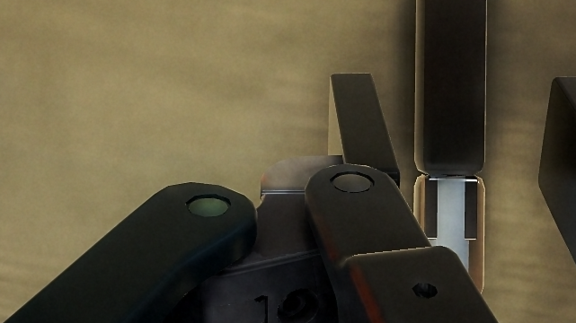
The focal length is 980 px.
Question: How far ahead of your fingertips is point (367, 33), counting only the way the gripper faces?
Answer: 3.0 centimetres

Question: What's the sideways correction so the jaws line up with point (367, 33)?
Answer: Left 1.3 centimetres

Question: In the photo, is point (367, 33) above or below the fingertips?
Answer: Above

